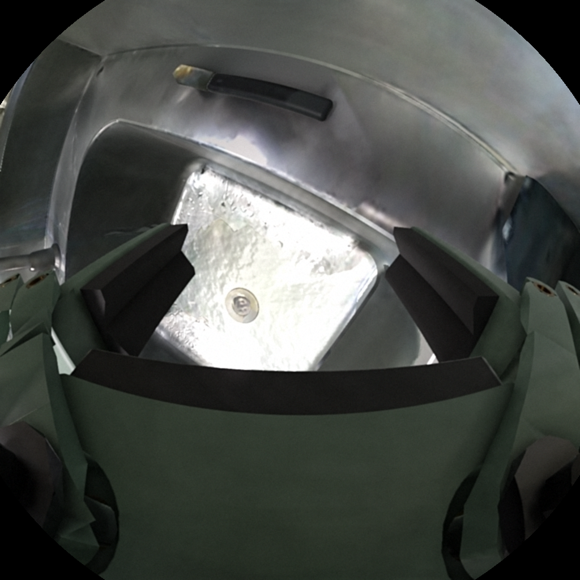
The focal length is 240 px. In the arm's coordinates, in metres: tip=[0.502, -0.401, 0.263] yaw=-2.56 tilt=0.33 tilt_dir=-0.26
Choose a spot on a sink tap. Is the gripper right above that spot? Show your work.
Sink tap: pixel (39, 259)
Where the gripper would land: (333, 228)
Error right in the picture ≈ -0.446 m
Error up in the picture ≈ -0.016 m
Picture right, in the arm's axes = (cos(yaw), sin(yaw)) = (cos(-2.56), sin(-2.56)) = (-0.836, -0.549)
Picture up, in the arm's axes = (-sin(yaw), cos(yaw)) = (0.549, -0.836)
Move = error right × picture right + error up × picture up = -0.446 × (-0.836, -0.549) + (-0.016) × (0.549, -0.836) = (0.364, 0.258) m
New position = tip + move = (0.502, -0.401) + (0.364, 0.258) = (0.866, -0.143) m
Length of the move = √(0.364² + 0.258²) = 0.446 m
Lined up (within 0.02 m)? 0.446 ≥ 0.02, so no
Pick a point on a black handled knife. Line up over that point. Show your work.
Black handled knife: pixel (253, 85)
Where the gripper would land: (333, 228)
Error right in the picture ≈ -0.051 m
Error up in the picture ≈ 0.127 m
Picture right, in the arm's axes = (cos(yaw), sin(yaw)) = (cos(-2.56), sin(-2.56)) = (-0.836, -0.549)
Picture up, in the arm's axes = (-sin(yaw), cos(yaw)) = (0.549, -0.836)
Move = error right × picture right + error up × picture up = -0.051 × (-0.836, -0.549) + 0.127 × (0.549, -0.836) = (0.112, -0.078) m
New position = tip + move = (0.502, -0.401) + (0.112, -0.078) = (0.614, -0.479) m
Length of the move = √(0.112² + (-0.078)²) = 0.136 m
Lined up before moving (within 0.02 m)? 0.136 ≥ 0.02, so no
